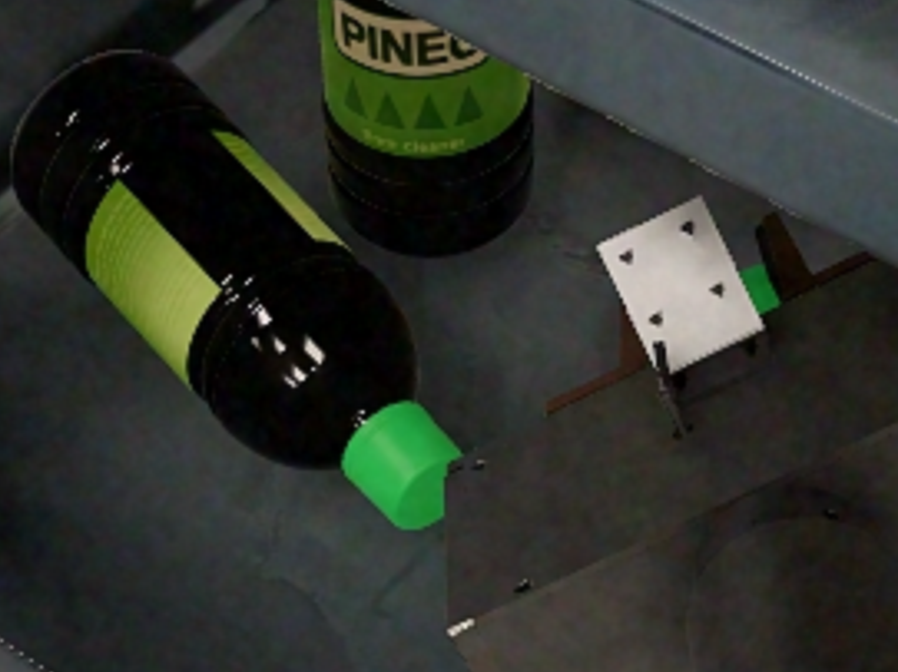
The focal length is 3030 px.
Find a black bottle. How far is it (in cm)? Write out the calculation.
Location: (273, 355)
Opposite edges: (138, 330), (290, 188)
Apparent size = √((290 - 138)² + (330 - 188)²) = 208 px
Physical size ≈ 6.4 cm
Distance from the camera = focal length · physical size / apparent size = 3030 · 6.4 / 208 = 93.2 cm
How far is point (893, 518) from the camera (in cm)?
64.7
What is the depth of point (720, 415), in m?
0.680
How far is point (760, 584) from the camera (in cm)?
60.2
